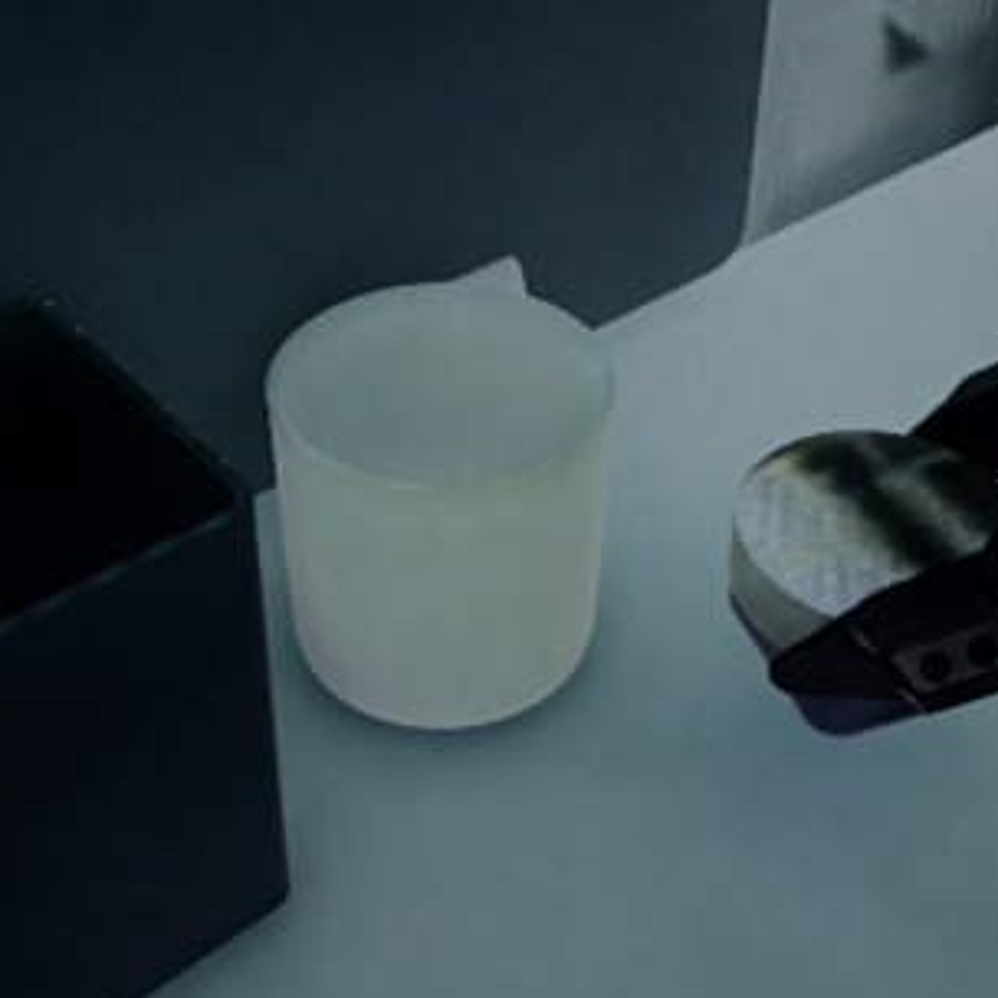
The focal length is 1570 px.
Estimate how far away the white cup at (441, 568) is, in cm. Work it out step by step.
True span ≈ 10.8 cm
Edges: (441, 283), (441, 728)
Span in the image = 728 - 283 = 445 px
Distance from the camera = focal length · true span / span in the image = 1570 · 10.8 / 445 = 38.1 cm
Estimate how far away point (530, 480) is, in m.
0.34
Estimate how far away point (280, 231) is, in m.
0.39
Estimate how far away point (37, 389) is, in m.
0.34
